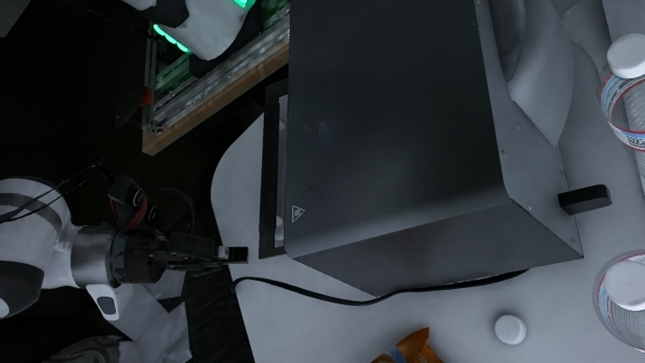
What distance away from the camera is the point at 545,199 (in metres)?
0.443

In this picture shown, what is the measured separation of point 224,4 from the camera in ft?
2.976

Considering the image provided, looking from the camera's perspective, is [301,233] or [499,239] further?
[301,233]

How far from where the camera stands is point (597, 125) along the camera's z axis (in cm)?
54.8

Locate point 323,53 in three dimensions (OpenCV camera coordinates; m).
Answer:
(0.001, -0.125, 0.533)

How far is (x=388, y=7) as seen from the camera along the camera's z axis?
0.496 metres

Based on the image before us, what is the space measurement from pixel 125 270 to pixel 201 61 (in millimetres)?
417

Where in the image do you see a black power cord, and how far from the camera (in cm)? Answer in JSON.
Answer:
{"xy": [469, 283], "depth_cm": 55.6}

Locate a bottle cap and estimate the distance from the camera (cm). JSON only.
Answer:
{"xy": [511, 327], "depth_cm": 52.3}

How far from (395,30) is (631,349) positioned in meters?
0.340

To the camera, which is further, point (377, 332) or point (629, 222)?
point (377, 332)

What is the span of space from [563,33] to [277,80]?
22.88 inches

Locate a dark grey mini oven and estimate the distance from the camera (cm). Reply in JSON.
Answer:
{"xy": [428, 147], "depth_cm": 41.6}

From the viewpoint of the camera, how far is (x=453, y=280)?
1.815 feet

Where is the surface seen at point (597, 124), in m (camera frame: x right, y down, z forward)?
(0.276, -0.057, 0.548)

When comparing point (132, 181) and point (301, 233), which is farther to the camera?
point (132, 181)

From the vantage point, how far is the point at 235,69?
3.224ft

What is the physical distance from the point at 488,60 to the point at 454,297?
0.270m

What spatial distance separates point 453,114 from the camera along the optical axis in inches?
16.19

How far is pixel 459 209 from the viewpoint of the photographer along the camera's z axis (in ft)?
1.276
